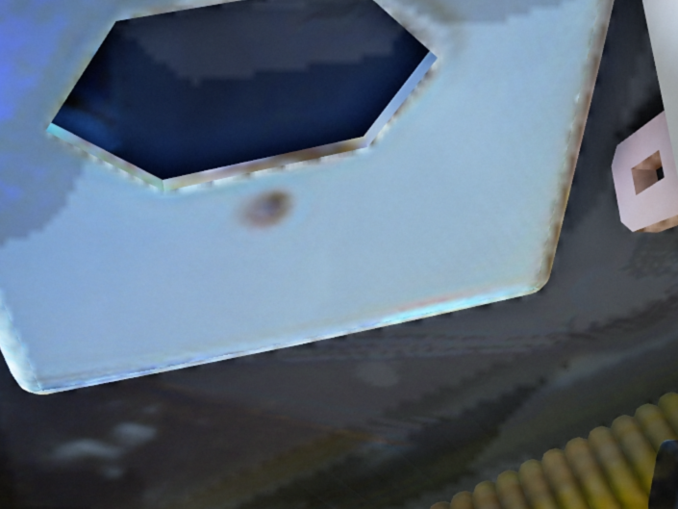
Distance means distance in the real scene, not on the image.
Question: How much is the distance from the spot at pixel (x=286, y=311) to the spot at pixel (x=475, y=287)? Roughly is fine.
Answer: Estimated: 1 inch.

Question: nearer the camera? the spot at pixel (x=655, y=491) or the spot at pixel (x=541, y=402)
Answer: I'd say the spot at pixel (x=655, y=491).

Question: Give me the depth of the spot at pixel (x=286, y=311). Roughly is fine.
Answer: 5 inches.

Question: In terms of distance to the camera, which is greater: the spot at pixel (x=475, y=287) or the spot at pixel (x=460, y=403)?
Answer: I think the spot at pixel (x=460, y=403).

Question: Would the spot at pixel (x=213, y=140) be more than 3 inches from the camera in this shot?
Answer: yes

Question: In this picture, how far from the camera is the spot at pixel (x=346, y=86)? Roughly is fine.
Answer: Around 4 inches.

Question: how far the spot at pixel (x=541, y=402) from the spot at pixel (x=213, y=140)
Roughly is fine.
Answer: Around 3 inches.

